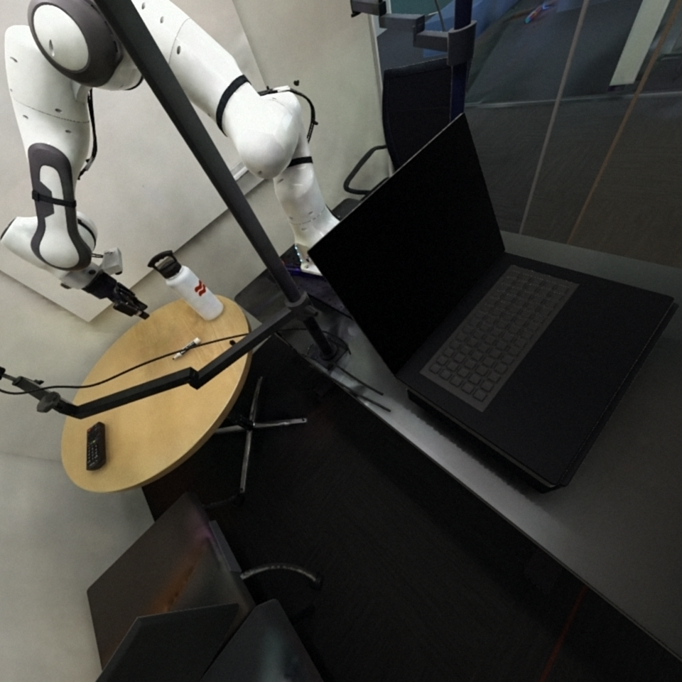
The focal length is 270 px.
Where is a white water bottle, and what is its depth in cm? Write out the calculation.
Pixel: (195, 298)
Edge pixels: (175, 274), (217, 316)
Span in the image = √((217 - 175)² + (316 - 274)²) = 59 px
True span ≈ 21.4 cm
Distance = focal length × true span / span in the image = 270 × 21.4 / 59 = 97.9 cm
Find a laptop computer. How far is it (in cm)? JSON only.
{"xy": [472, 355], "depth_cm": 44.6}
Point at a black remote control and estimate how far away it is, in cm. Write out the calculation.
Pixel: (95, 431)
Edge pixels: (96, 470), (97, 422)
Span in the image = √((97 - 96)² + (470 - 422)²) = 48 px
True span ≈ 15.9 cm
Distance = focal length × true span / span in the image = 270 × 15.9 / 48 = 89.4 cm
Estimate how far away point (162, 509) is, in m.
1.429
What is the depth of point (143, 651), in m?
0.534
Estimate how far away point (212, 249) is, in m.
1.336
